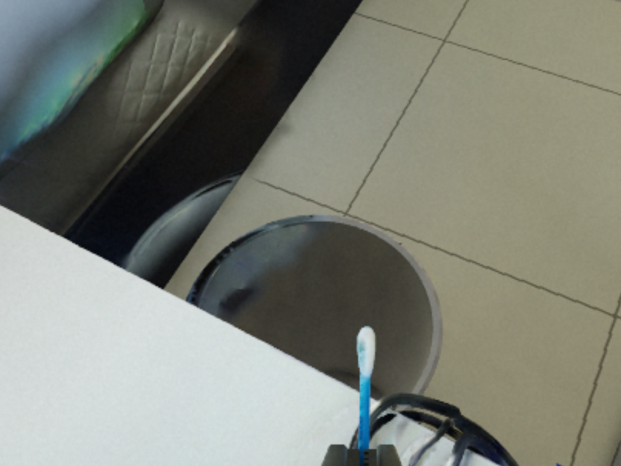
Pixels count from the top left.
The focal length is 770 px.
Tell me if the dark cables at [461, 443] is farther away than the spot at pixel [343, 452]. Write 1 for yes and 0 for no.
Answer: 1
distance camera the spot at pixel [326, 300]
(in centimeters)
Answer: 96.4 cm.
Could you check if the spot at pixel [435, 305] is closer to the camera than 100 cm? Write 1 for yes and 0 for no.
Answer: 1
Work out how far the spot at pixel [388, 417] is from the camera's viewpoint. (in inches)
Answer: 10.7 in.
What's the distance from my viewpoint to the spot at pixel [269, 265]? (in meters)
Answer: 0.881 m.
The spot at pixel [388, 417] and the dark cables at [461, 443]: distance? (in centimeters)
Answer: 2.7 cm.
